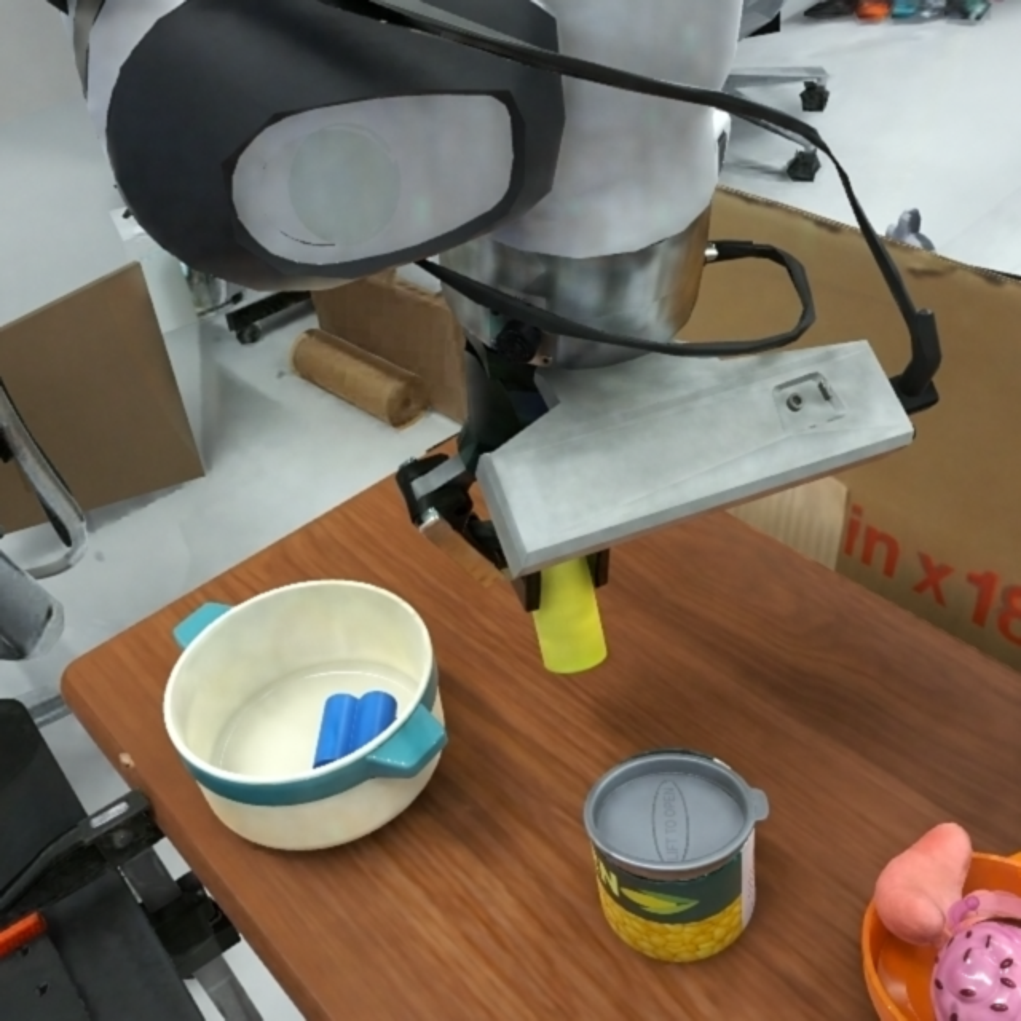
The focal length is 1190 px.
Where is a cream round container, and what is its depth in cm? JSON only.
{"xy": [235, 672], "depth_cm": 60.0}
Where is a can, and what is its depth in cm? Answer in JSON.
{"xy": [688, 812], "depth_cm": 46.6}
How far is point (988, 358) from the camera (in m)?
0.557
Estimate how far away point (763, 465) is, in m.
0.362
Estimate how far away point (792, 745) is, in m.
0.553
